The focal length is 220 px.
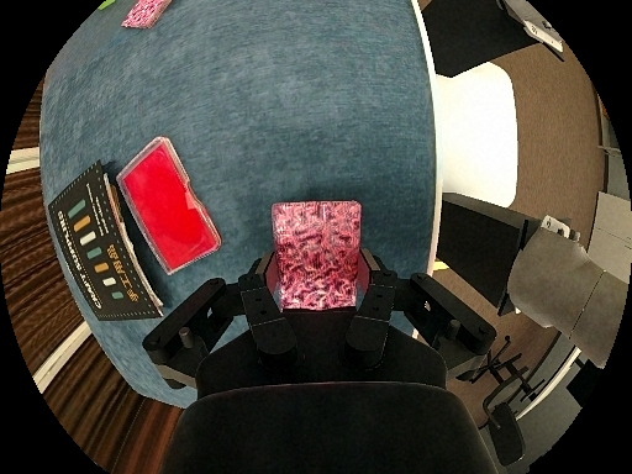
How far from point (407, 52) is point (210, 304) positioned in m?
0.264

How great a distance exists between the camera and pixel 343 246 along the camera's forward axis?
0.485 ft

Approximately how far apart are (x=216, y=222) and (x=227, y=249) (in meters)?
0.030

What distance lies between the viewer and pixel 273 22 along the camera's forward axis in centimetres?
13.5

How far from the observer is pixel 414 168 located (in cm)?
18.9

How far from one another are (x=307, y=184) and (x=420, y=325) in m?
0.145

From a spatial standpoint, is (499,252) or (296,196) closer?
(296,196)

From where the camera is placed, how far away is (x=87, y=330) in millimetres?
368

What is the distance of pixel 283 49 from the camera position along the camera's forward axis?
0.147 meters

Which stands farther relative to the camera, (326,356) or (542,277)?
(542,277)

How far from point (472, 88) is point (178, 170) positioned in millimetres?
793

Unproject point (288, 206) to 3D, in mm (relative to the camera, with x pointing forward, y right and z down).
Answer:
(139, -18, -20)

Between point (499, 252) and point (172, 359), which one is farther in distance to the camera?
point (499, 252)

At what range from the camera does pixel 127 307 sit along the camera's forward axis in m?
0.191

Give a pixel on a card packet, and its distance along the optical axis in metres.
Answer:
(319, 266), 0.152 metres

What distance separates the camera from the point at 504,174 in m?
0.542

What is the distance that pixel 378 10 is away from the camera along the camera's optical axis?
0.130 meters

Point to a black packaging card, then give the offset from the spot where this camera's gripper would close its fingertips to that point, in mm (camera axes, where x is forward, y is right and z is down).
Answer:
(82,228), offset (1, -286, -29)

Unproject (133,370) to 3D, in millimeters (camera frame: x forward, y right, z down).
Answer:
(284, -385, 283)
